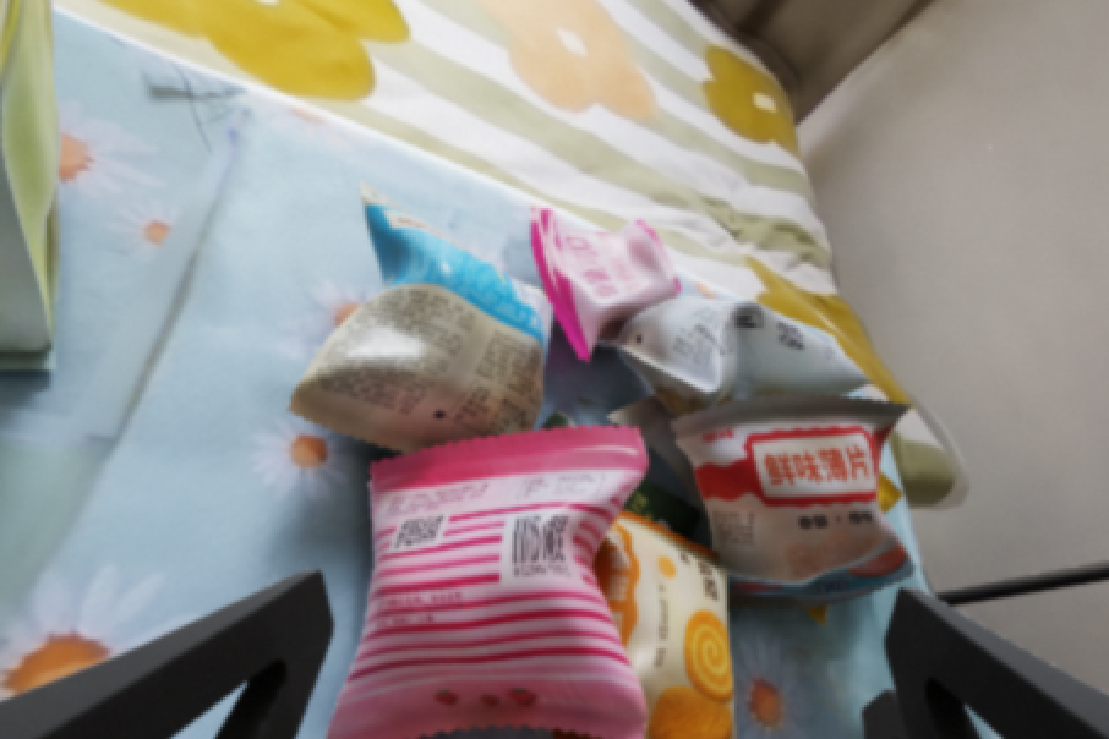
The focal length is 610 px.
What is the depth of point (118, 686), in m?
0.07
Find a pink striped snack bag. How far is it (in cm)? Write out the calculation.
Pixel: (483, 517)
Endpoints: (485, 438), (485, 726)
Span in pixels = 726 − 438 = 288 px
True span ≈ 10.5 cm
Depth = focal length × true span / span in pixels = 610 × 10.5 / 288 = 22.2 cm
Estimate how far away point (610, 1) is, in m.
0.99
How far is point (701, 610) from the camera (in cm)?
26.4
